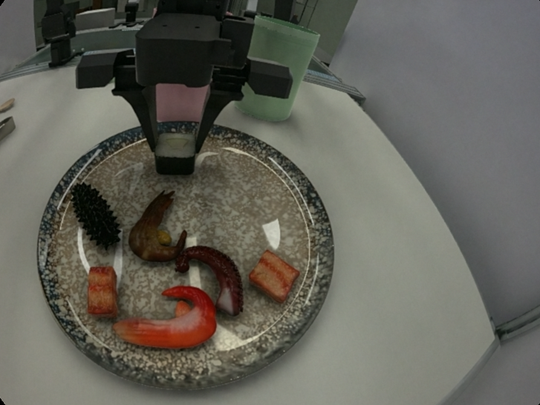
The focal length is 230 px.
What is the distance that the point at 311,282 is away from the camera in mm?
181

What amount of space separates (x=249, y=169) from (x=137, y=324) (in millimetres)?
192

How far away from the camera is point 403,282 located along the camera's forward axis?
230 millimetres

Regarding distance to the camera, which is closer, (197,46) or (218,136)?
(197,46)

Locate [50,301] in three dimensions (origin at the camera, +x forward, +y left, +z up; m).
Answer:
(0.100, 0.156, -0.070)

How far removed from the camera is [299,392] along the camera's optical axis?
5.34 inches

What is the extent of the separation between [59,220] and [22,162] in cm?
16.1

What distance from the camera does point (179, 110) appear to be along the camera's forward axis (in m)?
0.278

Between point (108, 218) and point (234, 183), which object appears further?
point (234, 183)

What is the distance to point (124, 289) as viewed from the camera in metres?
0.140

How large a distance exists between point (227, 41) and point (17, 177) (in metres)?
0.305

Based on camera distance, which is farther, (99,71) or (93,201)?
(93,201)

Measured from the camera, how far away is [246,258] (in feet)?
0.614

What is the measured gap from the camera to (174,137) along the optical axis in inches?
8.51

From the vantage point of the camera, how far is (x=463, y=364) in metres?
0.167

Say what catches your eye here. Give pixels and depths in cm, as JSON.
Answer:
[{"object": "black spiky food", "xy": [108, 232], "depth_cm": 14.8}, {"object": "orange shrimp", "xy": [151, 334], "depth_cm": 11.7}, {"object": "brown curved food", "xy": [149, 221], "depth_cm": 16.9}, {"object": "dark red curved food", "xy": [213, 258], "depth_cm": 16.5}]

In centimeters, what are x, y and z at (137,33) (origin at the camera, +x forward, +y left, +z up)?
(8.7, 7.2, 9.1)
